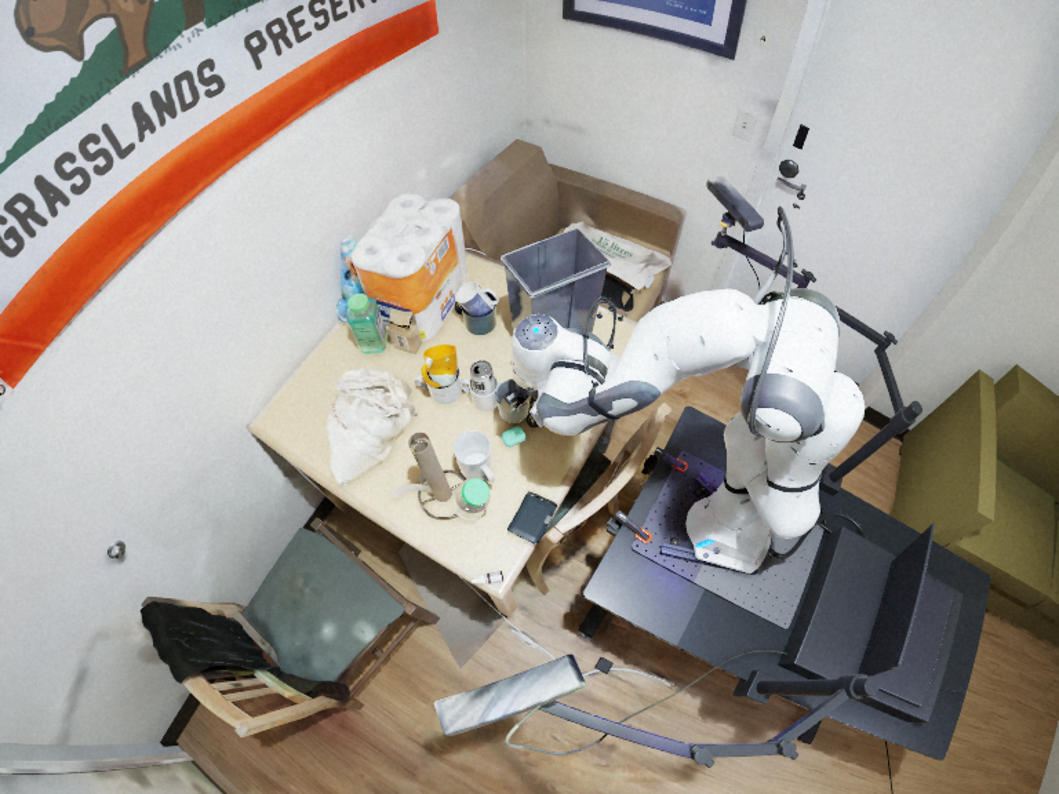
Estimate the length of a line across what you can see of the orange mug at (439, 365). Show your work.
Real size ≈ 11.7 cm
Edge pixels: (439, 344), (439, 387)
Size in the image = 387 - 344 = 43 px
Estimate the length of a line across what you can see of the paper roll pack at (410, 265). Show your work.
Real size ≈ 39.2 cm
Edge pixels: (382, 315), (449, 198)
Size in the image = sqrt((449 - 382)^2 + (315 - 198)^2) = 135 px
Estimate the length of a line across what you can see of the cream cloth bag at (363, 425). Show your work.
Real size ≈ 18.9 cm
Edge pixels: (333, 403), (391, 447)
Size in the image = sqrt((391 - 333)^2 + (447 - 403)^2) = 73 px
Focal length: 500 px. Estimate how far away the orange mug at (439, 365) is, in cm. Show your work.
Distance from the camera = focal length * real size / size in the image = 500 * 11.7 / 43 = 136.0 cm
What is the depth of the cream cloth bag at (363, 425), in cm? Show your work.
Distance from the camera = focal length * real size / size in the image = 500 * 18.9 / 73 = 129.5 cm
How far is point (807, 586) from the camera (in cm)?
107.6
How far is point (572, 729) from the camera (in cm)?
154.9
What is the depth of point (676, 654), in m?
1.69
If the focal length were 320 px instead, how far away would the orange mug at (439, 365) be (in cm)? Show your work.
Distance from the camera = focal length * real size / size in the image = 320 * 11.7 / 43 = 87.1 cm
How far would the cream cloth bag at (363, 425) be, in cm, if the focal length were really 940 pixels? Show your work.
Distance from the camera = focal length * real size / size in the image = 940 * 18.9 / 73 = 243.4 cm
